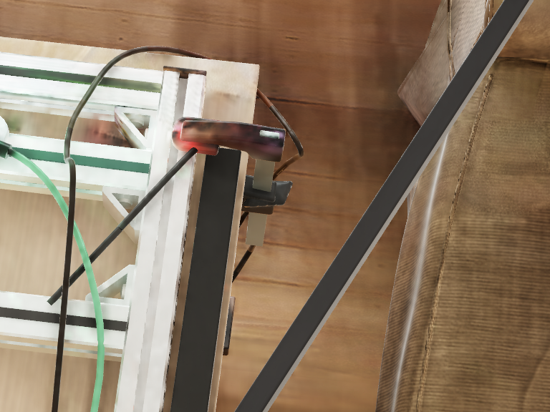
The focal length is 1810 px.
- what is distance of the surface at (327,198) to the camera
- 2.37 metres
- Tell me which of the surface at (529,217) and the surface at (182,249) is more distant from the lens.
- the surface at (529,217)
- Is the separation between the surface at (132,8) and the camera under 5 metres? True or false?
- true
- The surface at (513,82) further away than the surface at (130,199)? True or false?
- true
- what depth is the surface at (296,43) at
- 2.46 metres
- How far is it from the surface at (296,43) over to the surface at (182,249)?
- 0.98 metres
